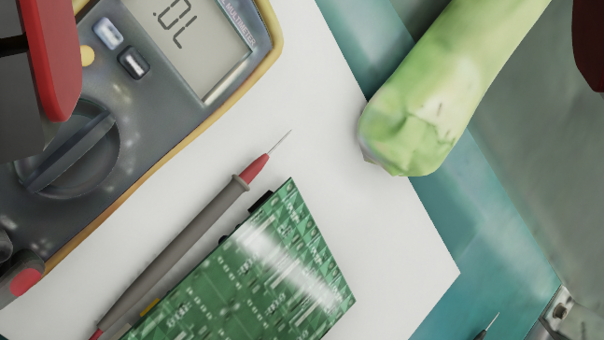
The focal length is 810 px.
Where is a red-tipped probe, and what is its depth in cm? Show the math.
Position in the image: (137, 289)
Edges: (97, 326), (290, 133)
Span in pixels = √((290 - 97)² + (326 - 133)²) = 273 px
True span ≈ 14.5 cm
Depth = focal length · true span / span in pixels = 810 · 14.5 / 273 = 43.0 cm
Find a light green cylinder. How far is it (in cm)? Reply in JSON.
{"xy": [493, 21], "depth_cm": 51.4}
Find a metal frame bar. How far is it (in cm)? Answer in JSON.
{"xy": [596, 330], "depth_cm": 83.1}
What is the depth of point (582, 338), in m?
0.834
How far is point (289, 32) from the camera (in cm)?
44.4
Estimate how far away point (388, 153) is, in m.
0.494
